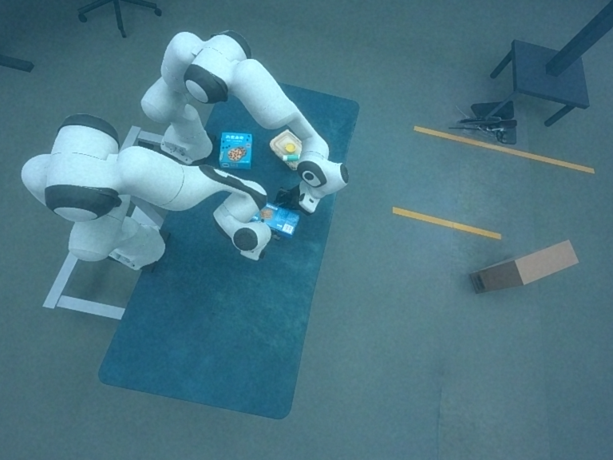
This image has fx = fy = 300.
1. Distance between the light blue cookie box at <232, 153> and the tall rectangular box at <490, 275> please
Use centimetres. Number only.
173
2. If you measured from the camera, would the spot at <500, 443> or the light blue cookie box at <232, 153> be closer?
light blue cookie box at <232, 153>
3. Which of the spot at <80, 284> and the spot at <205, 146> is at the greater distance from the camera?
spot at <80, 284>
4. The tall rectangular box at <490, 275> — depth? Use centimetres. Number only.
190
